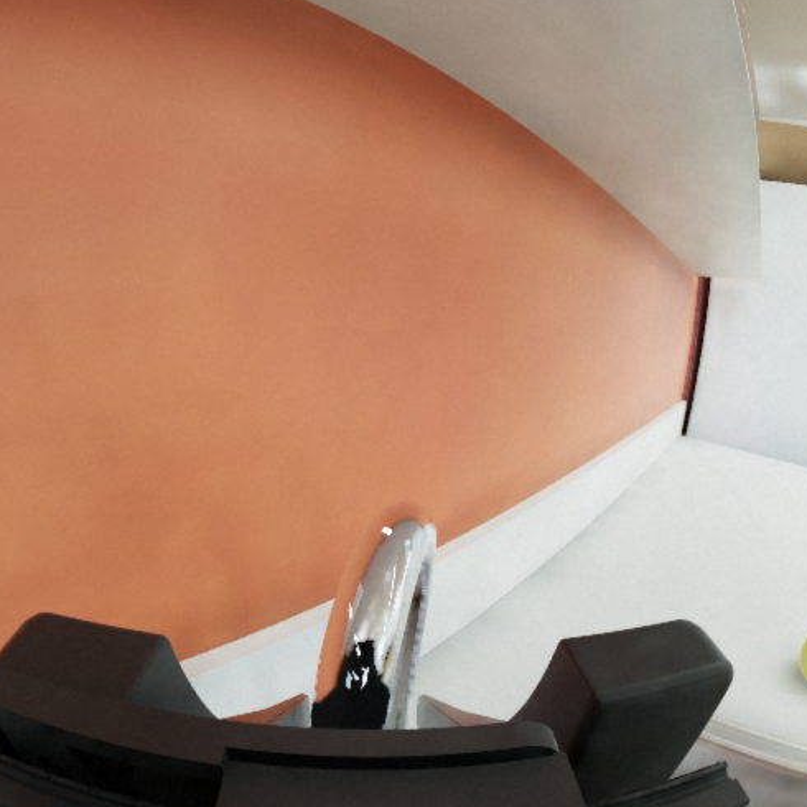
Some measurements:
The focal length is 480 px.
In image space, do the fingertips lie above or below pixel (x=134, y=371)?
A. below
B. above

A

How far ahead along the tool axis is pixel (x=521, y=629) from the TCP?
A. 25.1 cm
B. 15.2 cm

A

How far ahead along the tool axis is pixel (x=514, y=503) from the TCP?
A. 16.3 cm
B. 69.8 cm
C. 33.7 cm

C

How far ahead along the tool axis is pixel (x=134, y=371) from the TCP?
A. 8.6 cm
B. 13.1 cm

A

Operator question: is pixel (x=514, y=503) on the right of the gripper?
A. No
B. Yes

B

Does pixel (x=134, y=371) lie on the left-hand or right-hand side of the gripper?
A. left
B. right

A

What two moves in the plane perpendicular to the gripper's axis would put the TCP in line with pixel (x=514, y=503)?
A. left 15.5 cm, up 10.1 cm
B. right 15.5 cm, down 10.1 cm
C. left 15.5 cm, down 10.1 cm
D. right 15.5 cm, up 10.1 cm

B

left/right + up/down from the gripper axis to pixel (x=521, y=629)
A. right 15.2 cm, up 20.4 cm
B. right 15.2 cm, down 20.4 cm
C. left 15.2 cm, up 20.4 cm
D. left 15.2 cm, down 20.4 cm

B

